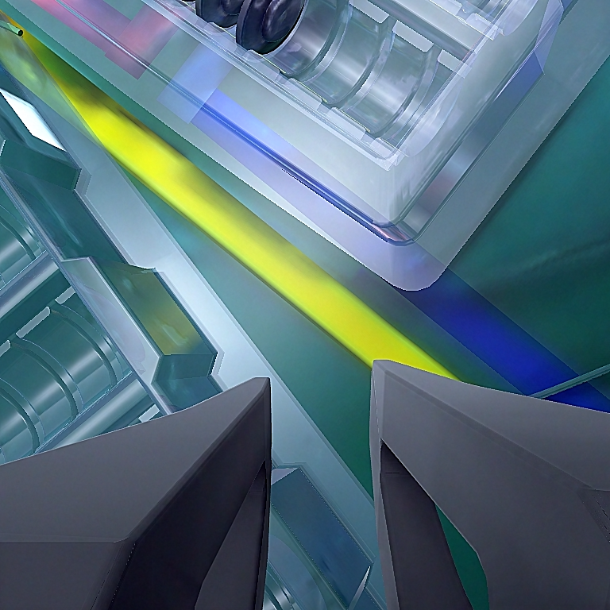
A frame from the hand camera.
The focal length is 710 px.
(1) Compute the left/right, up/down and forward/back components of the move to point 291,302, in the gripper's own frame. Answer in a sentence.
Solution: Measured from the fingertips in the end effector's frame, point 291,302 lies 8 millimetres to the left, 46 millimetres down and 160 millimetres forward.
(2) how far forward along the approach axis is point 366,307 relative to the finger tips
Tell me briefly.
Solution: Estimated 154 millimetres.
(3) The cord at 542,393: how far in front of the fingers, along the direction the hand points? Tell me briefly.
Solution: Close to 121 millimetres.
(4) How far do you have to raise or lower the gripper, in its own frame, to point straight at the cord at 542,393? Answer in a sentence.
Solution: Move the gripper 64 millimetres down.
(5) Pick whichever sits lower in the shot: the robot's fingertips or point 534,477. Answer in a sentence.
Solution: In the shot, point 534,477 appears lower than the robot's fingertips.
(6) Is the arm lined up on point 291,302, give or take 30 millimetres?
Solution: No
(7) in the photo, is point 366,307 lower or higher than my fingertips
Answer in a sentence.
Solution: Point 366,307 is higher in the photo.
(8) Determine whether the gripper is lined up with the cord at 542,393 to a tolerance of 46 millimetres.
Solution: No
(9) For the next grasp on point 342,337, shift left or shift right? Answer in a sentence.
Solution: I'd say right.
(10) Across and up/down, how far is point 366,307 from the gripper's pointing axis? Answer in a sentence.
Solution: Aligning the claw with point 366,307 in the tool frame takes 21 millimetres to the right and 46 millimetres down.
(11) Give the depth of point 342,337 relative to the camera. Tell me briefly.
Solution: 271 millimetres from the camera.
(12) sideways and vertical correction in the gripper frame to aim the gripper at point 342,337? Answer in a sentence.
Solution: Go 12 millimetres to the right and 56 millimetres down.
